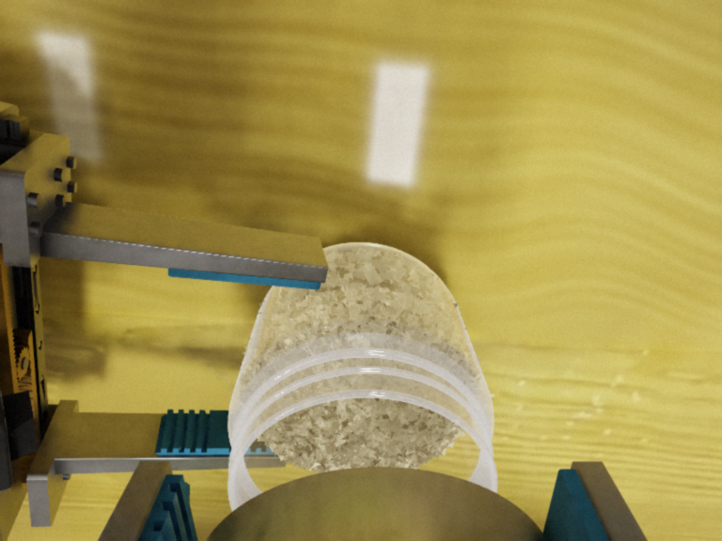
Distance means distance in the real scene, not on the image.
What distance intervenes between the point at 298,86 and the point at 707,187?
0.166 meters

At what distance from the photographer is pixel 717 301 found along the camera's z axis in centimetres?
22.6

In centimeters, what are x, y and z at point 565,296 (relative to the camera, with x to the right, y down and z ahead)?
(9.1, 1.1, 22.3)

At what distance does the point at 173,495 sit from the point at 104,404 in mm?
181

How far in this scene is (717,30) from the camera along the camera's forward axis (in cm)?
17.6

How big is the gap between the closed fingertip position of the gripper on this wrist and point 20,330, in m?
0.125

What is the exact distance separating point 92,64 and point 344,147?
3.70 inches

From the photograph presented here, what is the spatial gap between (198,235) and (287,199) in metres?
0.053

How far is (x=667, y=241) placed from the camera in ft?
0.696

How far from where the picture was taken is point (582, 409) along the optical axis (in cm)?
25.3

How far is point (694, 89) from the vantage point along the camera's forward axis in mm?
185

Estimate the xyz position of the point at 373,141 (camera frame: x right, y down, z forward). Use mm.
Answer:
(5, -49, 192)

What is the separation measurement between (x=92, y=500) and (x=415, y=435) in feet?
0.664

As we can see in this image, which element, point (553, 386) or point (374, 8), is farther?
point (553, 386)

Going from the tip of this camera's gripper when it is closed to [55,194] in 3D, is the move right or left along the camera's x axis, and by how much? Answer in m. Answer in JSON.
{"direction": "left", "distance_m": 0.090}

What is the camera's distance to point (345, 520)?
8.9cm

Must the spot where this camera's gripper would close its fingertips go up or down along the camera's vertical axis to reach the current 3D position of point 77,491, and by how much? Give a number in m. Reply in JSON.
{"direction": "down", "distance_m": 0.073}

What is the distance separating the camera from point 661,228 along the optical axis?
0.209 m

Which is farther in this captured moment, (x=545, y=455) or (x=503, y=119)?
(x=545, y=455)

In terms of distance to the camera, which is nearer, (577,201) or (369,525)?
(369,525)

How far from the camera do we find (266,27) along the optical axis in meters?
0.174

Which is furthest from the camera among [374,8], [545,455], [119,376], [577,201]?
[545,455]

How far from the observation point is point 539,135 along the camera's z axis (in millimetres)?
192

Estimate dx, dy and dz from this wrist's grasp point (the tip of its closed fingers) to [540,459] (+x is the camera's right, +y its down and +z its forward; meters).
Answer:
(0.094, 0.053, 0.165)

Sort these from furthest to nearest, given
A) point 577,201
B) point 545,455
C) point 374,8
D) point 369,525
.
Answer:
point 545,455
point 577,201
point 374,8
point 369,525

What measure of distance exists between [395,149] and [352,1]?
0.053 metres

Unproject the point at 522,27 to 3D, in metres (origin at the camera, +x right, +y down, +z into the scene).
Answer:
(0.056, -0.085, 0.175)
